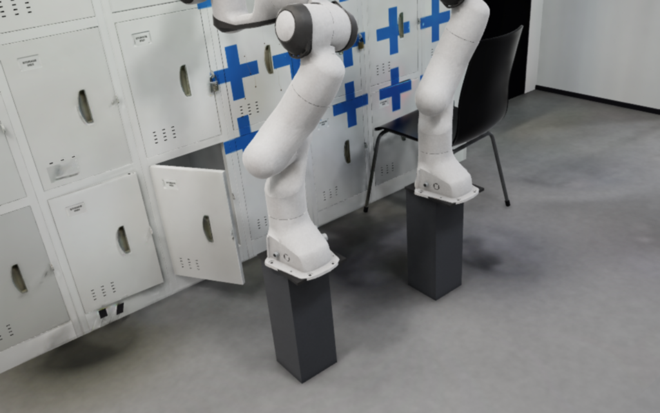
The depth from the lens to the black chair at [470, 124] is 2.30 m.
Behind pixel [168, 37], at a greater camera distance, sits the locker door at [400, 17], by 0.63 m.
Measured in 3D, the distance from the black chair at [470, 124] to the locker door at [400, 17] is 0.65 m.
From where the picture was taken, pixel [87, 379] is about 1.94 m away.
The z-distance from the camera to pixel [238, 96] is 2.23 m.
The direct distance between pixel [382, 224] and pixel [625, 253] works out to 0.99 m.
